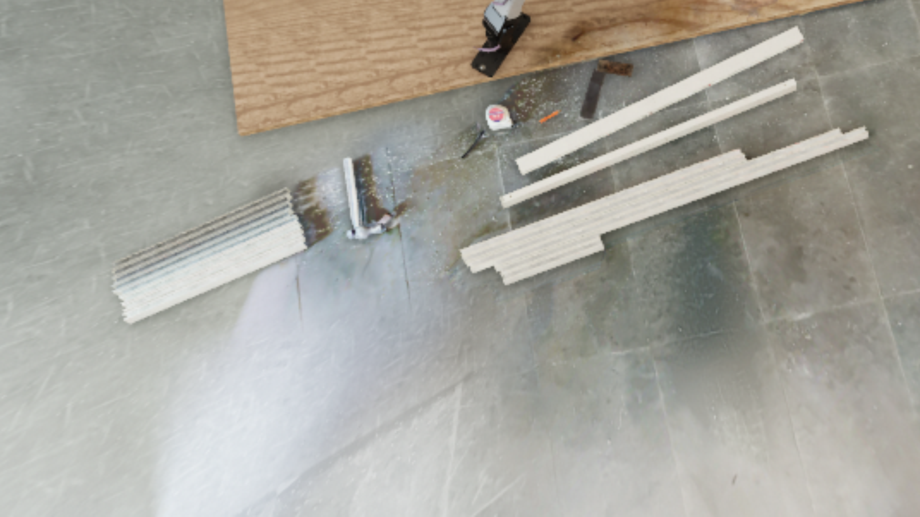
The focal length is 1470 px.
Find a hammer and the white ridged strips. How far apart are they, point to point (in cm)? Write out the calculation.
Hammer: at (354, 212), depth ≈ 380.8 cm
White ridged strips: at (213, 270), depth ≈ 380.1 cm
Difference in the image plane ≈ 39.3 cm
Depth difference = 380.8 - 380.1 = 0.7 cm
Distance = √(difference in the image plane² + depth difference²) = √(39.3² + 0.7²) = 39.3 cm
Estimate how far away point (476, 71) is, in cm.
390.1
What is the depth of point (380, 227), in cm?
376.8
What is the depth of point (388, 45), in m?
3.97
